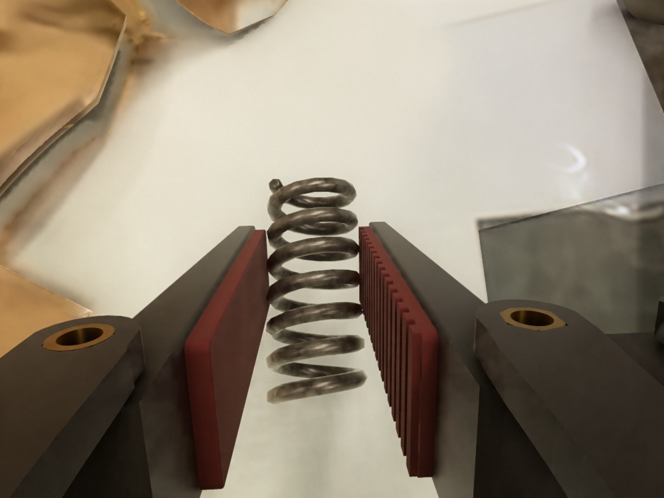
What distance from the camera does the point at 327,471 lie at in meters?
0.154

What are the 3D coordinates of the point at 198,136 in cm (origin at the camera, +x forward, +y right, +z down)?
(19.5, -5.8, -4.8)

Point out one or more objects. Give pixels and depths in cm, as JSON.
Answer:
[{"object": "metal spring", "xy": [342, 220], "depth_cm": 11.4}]

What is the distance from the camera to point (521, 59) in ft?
0.701

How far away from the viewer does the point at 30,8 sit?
174 mm

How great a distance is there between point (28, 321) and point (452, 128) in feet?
0.575

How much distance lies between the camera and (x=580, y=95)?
0.208 meters

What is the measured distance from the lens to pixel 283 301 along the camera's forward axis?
0.119m

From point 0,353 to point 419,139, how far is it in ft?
0.559

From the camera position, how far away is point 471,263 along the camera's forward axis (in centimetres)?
18.0

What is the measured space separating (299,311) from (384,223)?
0.034 m

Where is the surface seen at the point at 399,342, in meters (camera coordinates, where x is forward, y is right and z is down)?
(0.065, 0.010, 0.013)

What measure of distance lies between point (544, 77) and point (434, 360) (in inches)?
7.86

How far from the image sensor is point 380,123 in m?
0.200

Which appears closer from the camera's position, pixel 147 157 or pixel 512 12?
pixel 147 157

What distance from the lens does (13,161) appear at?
15.0cm

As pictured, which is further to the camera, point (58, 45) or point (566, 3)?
point (566, 3)

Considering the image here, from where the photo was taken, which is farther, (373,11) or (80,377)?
(373,11)
